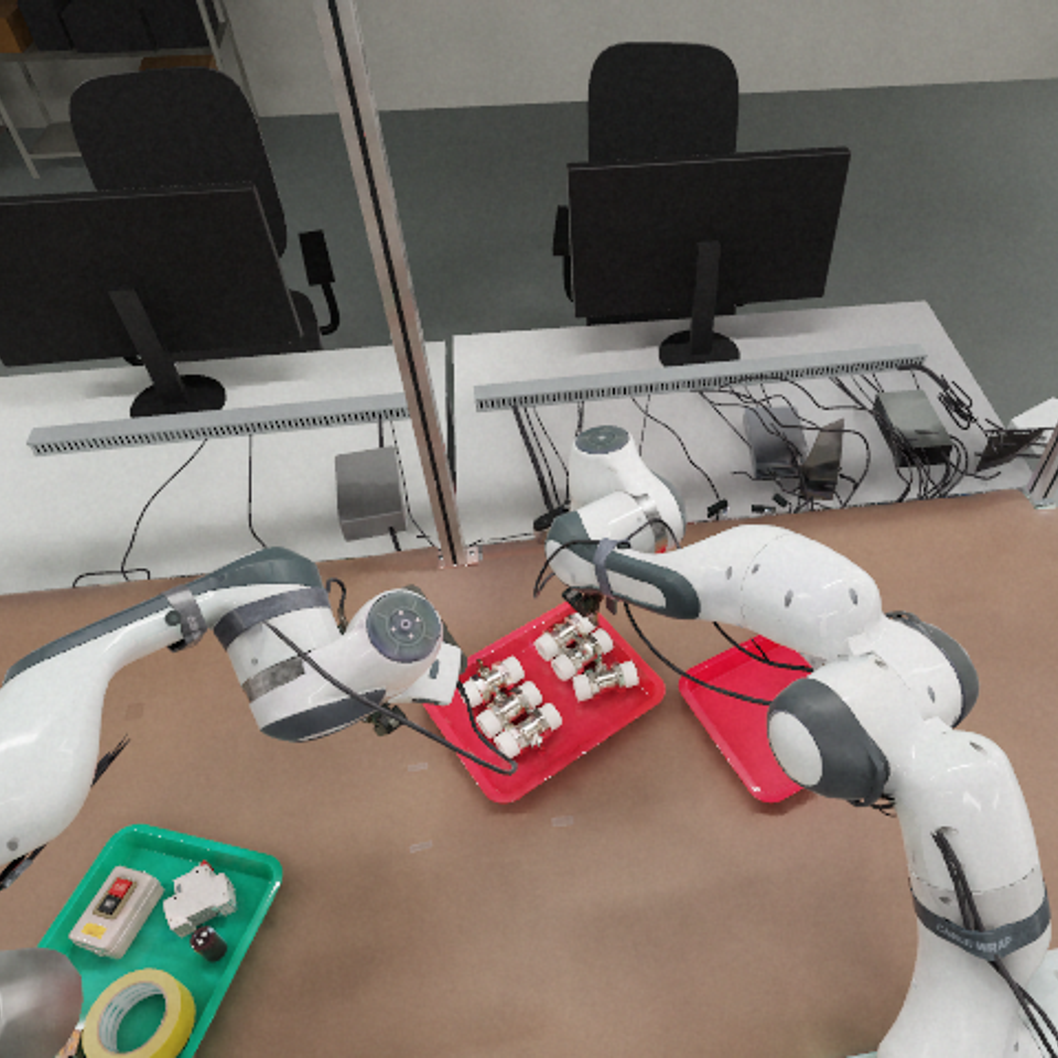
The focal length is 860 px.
### open gripper how much for the switch box near 100,935? Spell it out.
seventy-two millimetres

### What distance is the switch box near 100,935 from the camera at? Spell it out.
one thousand one hundred fourteen millimetres

### Which lies at a shorter distance from the camera: the pipe fitting near 501,719 or the yellow tape roll?
the yellow tape roll

### what's the real distance the white circuit breaker near 192,900 to the pipe fitting near 501,719
Spell it out.
four hundred seventy-three millimetres

